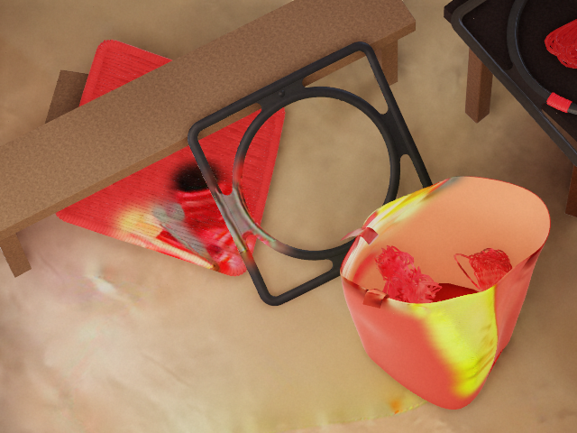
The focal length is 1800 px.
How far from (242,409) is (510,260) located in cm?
46.6

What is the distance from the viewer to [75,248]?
2858 millimetres

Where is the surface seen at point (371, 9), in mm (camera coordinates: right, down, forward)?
(129, -320, 2783)

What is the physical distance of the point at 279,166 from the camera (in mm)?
2902

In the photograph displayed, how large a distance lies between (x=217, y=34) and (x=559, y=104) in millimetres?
710

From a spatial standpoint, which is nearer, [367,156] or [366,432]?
[366,432]

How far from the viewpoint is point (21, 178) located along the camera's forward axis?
8.824 feet

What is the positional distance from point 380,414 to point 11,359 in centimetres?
58.2

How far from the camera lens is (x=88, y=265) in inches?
112.00

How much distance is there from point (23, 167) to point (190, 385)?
41.8 cm

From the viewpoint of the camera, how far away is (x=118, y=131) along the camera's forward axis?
2715 millimetres

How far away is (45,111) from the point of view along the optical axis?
2963 millimetres

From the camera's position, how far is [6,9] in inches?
120.17

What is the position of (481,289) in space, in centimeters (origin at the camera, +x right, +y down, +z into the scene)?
(29.3, 11.0, 271.9)

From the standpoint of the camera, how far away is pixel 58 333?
2805 millimetres

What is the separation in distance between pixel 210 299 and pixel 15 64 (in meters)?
0.545

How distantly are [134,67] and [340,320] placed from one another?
523 millimetres

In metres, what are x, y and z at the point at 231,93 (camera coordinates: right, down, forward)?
(-0.087, -0.187, 2.733)

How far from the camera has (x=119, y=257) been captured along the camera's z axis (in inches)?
112.13
